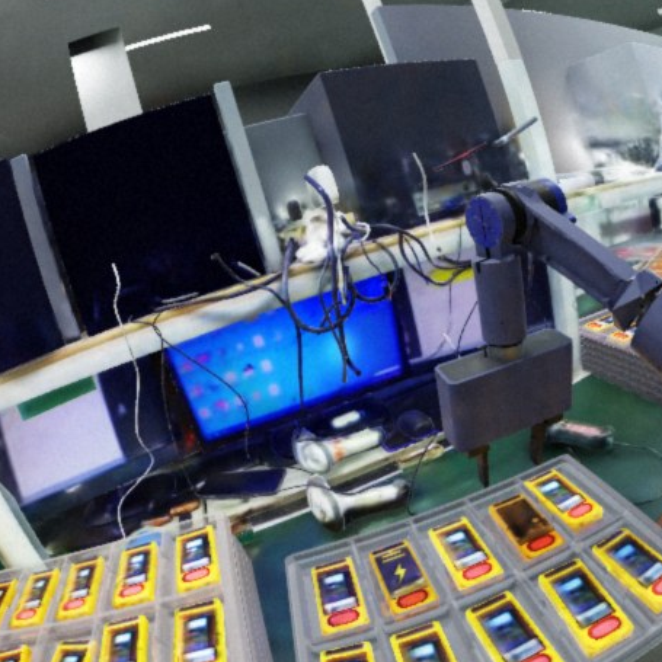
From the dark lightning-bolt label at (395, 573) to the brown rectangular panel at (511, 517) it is 18.0 centimeters.
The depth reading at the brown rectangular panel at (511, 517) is 54.5 centimeters.
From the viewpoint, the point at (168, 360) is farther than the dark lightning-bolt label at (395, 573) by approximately 26.3 centimeters.
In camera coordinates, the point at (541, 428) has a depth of 45.9 centimeters.
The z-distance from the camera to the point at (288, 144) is 85.3 centimeters.
